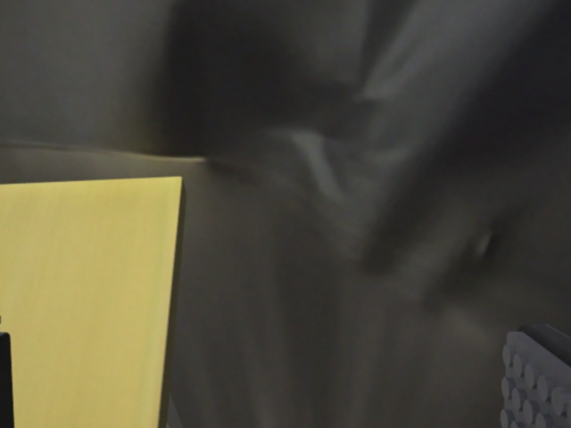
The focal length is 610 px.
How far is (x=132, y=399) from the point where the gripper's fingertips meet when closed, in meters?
0.315

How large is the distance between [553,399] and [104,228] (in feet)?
1.468

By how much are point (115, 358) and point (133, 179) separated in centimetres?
16.9

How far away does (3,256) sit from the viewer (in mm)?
467

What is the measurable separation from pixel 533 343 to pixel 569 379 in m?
0.013

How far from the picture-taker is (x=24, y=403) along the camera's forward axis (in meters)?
0.388

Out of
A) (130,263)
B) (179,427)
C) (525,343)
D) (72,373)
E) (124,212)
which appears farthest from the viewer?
(179,427)

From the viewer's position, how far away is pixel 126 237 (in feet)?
1.564

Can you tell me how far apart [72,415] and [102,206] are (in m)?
0.178

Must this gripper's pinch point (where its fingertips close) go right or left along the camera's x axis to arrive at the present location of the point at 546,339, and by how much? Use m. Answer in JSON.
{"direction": "right", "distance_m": 0.040}

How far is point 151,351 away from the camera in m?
0.410

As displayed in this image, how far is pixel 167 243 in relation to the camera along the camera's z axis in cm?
47.2

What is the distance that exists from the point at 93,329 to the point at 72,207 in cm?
12.2

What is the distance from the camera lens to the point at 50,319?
429 mm

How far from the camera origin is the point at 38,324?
0.426 m

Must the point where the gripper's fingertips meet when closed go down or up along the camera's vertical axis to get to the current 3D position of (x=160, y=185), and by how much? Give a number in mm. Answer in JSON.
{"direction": "up", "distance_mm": 50}

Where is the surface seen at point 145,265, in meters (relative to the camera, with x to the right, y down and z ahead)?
(-0.105, 0.039, 0.459)

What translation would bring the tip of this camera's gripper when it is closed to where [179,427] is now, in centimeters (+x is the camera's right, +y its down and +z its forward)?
(-13.1, 24.8, 67.6)

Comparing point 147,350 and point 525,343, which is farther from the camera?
point 147,350

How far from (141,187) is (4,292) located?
0.134 meters

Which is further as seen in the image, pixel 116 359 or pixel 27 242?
pixel 27 242

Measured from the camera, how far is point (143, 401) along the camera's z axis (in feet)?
1.270

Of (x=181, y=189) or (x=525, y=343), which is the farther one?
(x=181, y=189)

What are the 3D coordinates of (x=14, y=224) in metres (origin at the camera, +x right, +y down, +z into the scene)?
(-0.218, 0.008, 0.488)

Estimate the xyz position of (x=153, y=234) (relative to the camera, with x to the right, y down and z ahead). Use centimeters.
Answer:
(-10.4, 1.7, 47.8)

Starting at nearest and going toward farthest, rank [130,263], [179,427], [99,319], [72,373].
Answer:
[72,373], [99,319], [130,263], [179,427]

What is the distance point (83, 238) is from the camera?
1.565 ft
